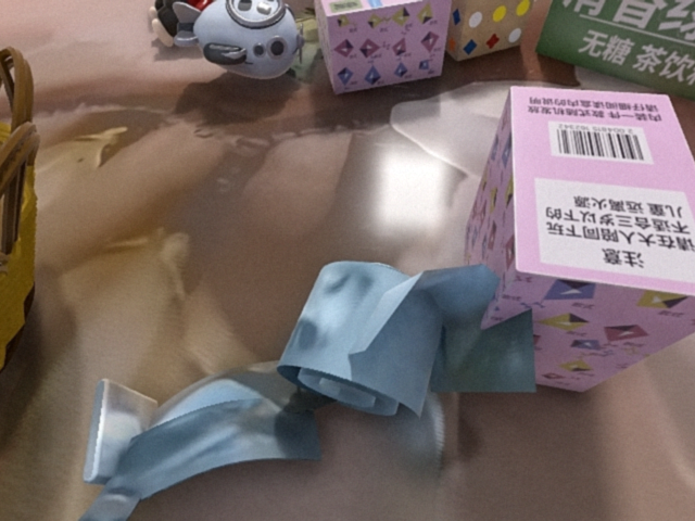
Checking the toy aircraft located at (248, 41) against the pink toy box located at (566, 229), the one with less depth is the pink toy box.
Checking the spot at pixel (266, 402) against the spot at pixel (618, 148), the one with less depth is the spot at pixel (618, 148).
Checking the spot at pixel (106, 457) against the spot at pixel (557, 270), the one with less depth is the spot at pixel (557, 270).
